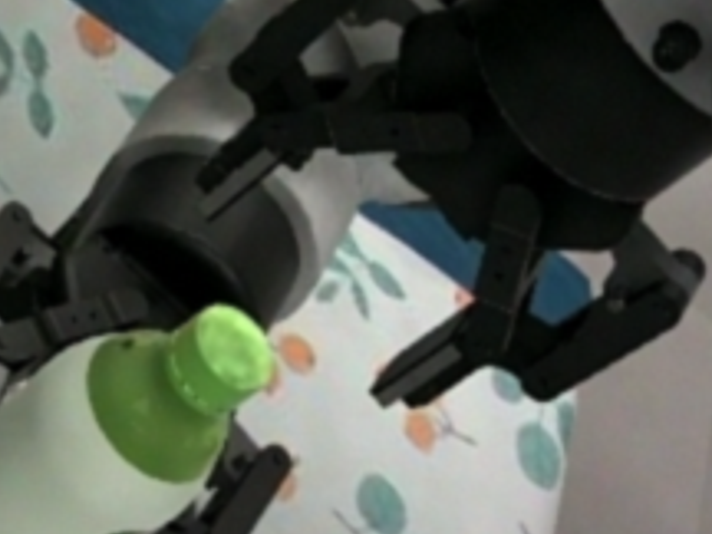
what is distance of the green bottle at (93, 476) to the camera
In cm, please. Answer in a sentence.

That's 92.9 cm.

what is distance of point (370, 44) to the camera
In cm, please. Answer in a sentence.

That's 109.4 cm.

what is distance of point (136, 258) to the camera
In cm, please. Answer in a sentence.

That's 104.6 cm.

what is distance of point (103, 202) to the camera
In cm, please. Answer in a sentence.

That's 107.2 cm.

